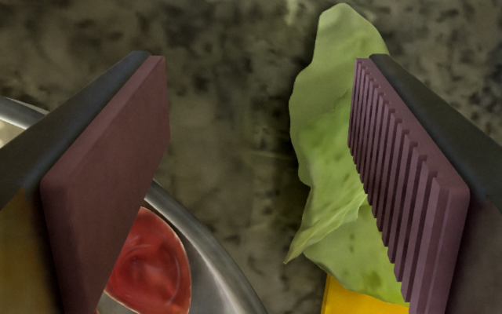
Query: How far should the fingers shift up or down, in the wrist frame, to be in line with the spot at pixel (374, 250)? In cm, please. Format: JSON Use signs: + is up.
Result: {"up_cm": -11.2}
Query: Tell me how the hand must move, in its own frame, to be at the spot at pixel (169, 223). In cm, please. Format: JSON Count right and up and forward as positive.
Result: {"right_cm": -4.3, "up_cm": -9.3, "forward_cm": 9.3}
Query: Along the approach axis only, how far from the fingertips to the spot at pixel (343, 29)? In cm, please. Format: JSON
Result: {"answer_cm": 13.9}
Query: Along the gripper's forward direction, how far do the fingertips have left to the spot at pixel (374, 250)? In cm, please. Format: JSON
Result: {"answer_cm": 10.1}
Query: Estimate the left/right move needed to align the gripper with the spot at pixel (343, 29). In cm, please. Format: JSON Count right as positive.
Result: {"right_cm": 3.9}
